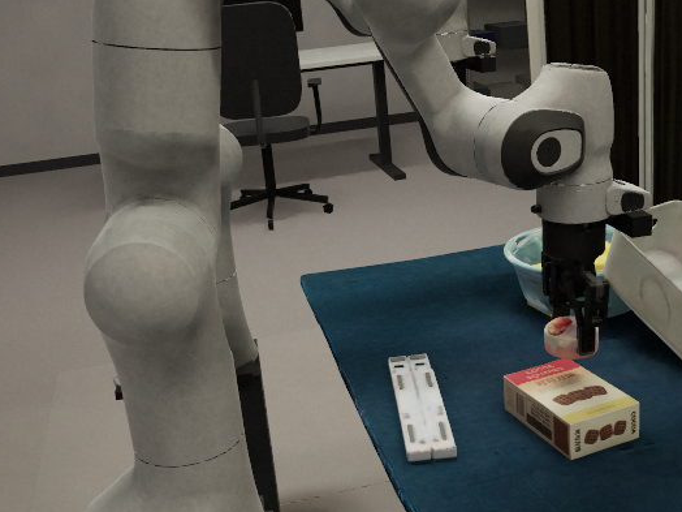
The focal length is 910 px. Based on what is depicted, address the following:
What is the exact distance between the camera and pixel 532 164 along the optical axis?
96.1 centimetres

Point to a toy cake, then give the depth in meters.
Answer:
[565, 339], 1.099 meters

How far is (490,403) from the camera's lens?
1215 mm

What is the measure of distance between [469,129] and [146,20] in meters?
0.406

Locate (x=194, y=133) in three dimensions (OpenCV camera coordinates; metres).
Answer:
(-0.125, -0.105, 0.781)

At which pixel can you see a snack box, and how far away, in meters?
(595, 416), 1.060 meters

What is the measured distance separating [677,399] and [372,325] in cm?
51.4

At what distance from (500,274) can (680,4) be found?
1.961ft

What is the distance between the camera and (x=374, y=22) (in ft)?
2.907

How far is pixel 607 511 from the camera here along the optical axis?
0.965 m

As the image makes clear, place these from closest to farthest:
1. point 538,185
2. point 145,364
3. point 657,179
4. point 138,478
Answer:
point 145,364, point 138,478, point 538,185, point 657,179

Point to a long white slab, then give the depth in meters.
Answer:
(432, 426), 1.141 meters

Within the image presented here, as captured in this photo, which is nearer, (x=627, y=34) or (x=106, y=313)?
(x=106, y=313)

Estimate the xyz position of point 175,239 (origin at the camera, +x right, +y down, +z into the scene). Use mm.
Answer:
(-138, -14, 760)

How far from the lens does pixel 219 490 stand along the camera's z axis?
0.882m

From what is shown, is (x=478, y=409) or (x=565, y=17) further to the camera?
(x=565, y=17)

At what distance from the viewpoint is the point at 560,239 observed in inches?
41.72

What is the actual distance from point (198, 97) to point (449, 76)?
1.180 feet

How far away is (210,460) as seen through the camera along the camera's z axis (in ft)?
2.854

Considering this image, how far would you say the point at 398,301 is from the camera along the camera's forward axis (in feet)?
5.233
